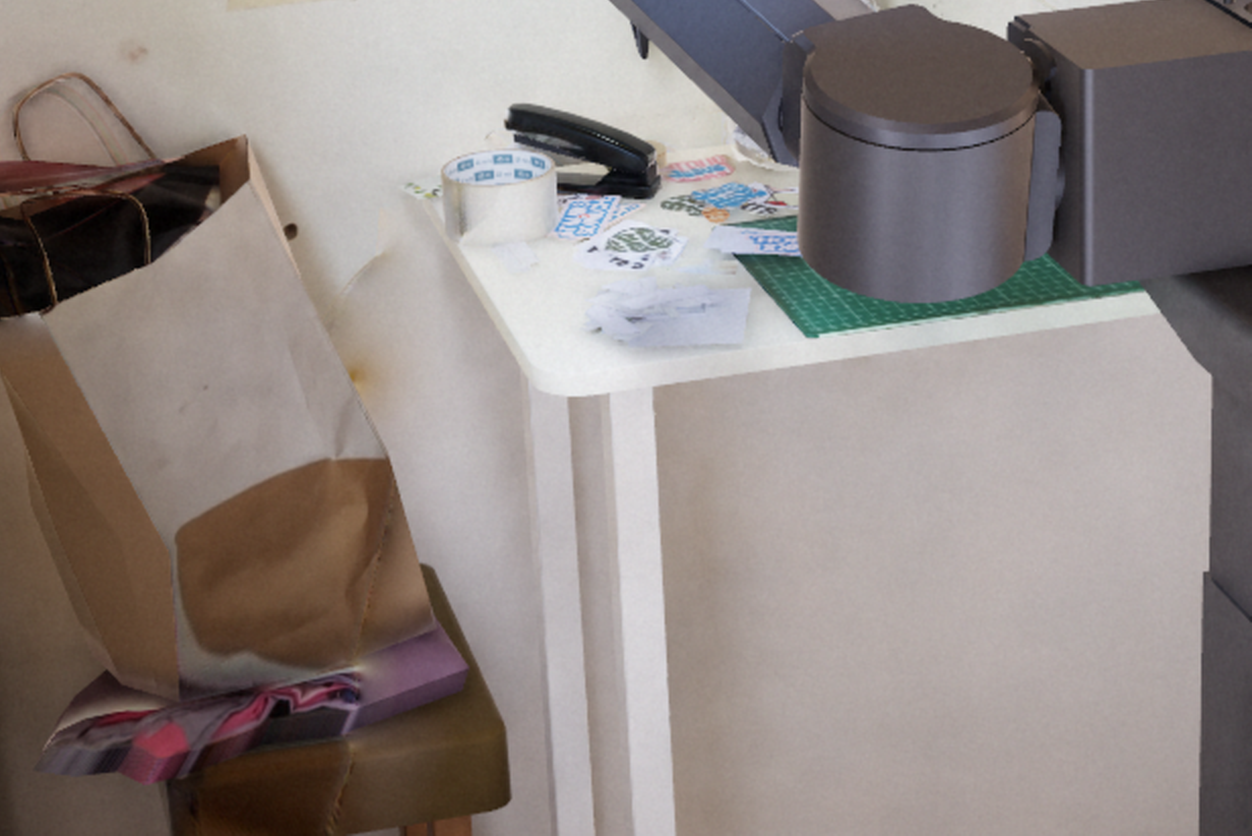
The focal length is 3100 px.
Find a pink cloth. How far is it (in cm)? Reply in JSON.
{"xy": [110, 745], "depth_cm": 212.2}
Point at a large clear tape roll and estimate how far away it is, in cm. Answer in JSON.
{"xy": [486, 186], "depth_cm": 215.8}
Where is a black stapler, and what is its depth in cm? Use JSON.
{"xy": [627, 175], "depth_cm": 224.8}
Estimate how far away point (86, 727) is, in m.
2.131
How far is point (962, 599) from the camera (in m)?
2.545
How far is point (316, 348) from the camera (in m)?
2.149
